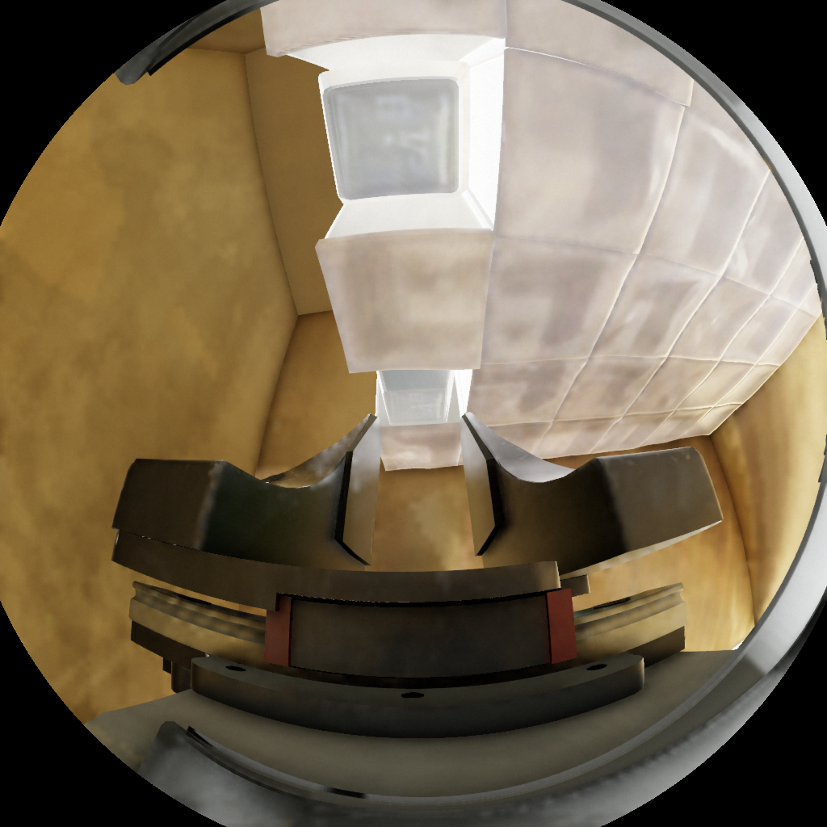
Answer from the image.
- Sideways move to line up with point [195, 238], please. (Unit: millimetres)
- Centering the tool tip on point [195, 238] calls for a sideways translation of 117 mm to the left.
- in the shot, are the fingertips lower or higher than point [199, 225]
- The fingertips are lower in the shot.
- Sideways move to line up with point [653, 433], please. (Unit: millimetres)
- Centering the tool tip on point [653, 433] calls for a sideways translation of 173 mm to the right.
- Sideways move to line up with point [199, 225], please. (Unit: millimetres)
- Centering the tool tip on point [199, 225] calls for a sideways translation of 117 mm to the left.
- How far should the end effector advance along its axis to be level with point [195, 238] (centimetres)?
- Along the gripper's pointing direction, point [195, 238] lies ahead of the fingertips by 6.4 cm.
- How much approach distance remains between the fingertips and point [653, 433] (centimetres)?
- Along the gripper's pointing direction, point [653, 433] lies ahead of the fingertips by 0.8 cm.
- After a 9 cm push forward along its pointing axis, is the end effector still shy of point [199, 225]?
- no
